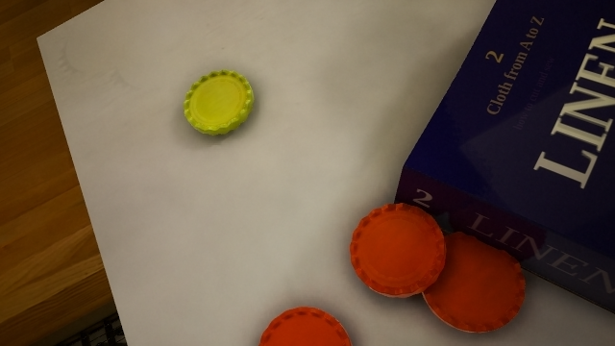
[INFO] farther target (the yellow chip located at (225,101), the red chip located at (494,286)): The yellow chip.
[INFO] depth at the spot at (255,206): 0.16 m.
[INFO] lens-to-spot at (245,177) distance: 0.17 m.
